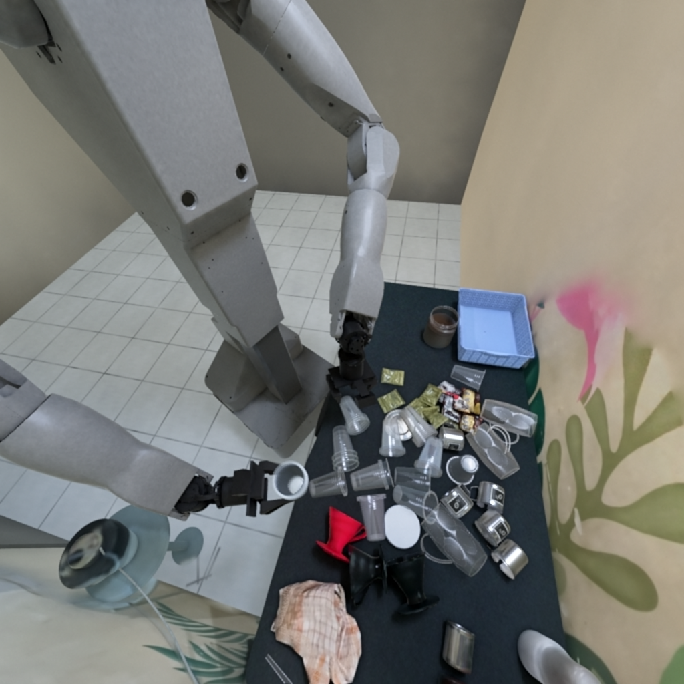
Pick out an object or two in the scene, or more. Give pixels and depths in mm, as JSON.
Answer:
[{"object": "cable reel", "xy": [83, 552], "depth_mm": 753}, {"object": "checked cloth", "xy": [303, 628], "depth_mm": 540}, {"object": "clear cup", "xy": [391, 439], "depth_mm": 727}, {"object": "black coffee dripper", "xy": [358, 561], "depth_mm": 570}, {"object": "blue plastic basket", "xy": [483, 318], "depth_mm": 1003}]

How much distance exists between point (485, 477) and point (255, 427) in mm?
970

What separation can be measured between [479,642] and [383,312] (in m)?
0.870

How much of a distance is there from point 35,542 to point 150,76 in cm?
171.8

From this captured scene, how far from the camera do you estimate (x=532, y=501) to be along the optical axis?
0.676 metres

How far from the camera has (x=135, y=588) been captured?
2.791 feet

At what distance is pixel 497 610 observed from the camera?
1.869 feet

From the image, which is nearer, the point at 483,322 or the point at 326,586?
the point at 326,586

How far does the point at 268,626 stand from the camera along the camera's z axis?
57.5 centimetres

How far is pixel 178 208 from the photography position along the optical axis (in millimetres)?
478

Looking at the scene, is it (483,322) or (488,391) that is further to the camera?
(483,322)

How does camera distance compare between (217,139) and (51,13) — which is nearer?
(51,13)

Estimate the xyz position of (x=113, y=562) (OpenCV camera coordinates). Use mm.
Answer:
(-636, 614, 774)

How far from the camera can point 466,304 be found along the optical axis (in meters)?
1.035

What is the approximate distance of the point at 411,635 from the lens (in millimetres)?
556

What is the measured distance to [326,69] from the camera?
0.533 meters

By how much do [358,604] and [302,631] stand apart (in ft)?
0.384

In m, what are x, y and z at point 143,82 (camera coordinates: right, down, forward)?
(-0.265, -0.346, 0.370)
